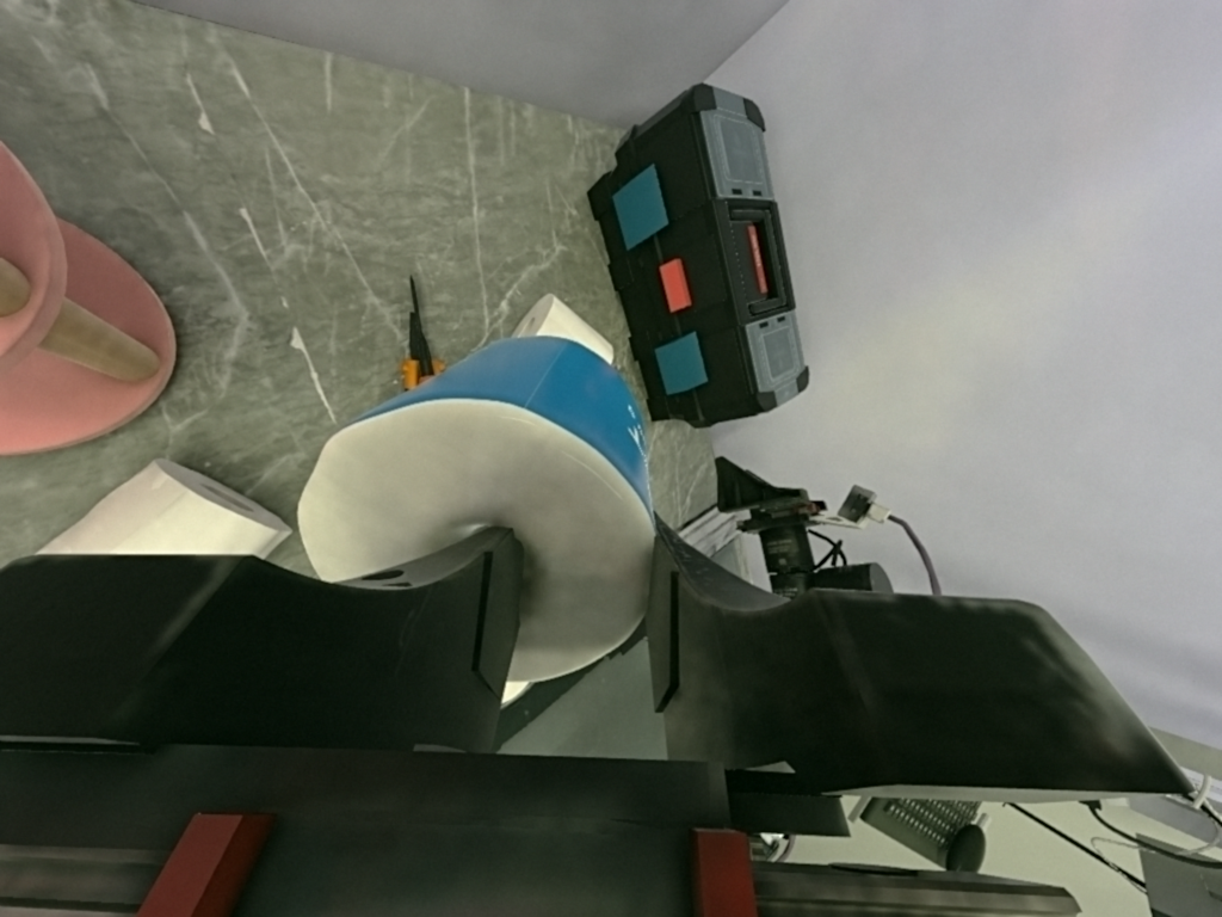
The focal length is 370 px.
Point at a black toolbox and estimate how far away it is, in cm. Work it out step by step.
Position in the image: (684, 308)
Endpoints: (608, 272), (783, 240)
Size in the image = sqrt((783 - 608)^2 + (272 - 240)^2) = 178 px
Physical size ≈ 26.5 cm
Distance from the camera = focal length * physical size / size in the image = 370 * 26.5 / 178 = 55.1 cm
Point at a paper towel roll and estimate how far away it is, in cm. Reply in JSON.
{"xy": [409, 469], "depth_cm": 9.9}
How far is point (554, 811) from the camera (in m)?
0.024
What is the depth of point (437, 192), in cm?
45.2
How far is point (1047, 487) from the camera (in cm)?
49.7
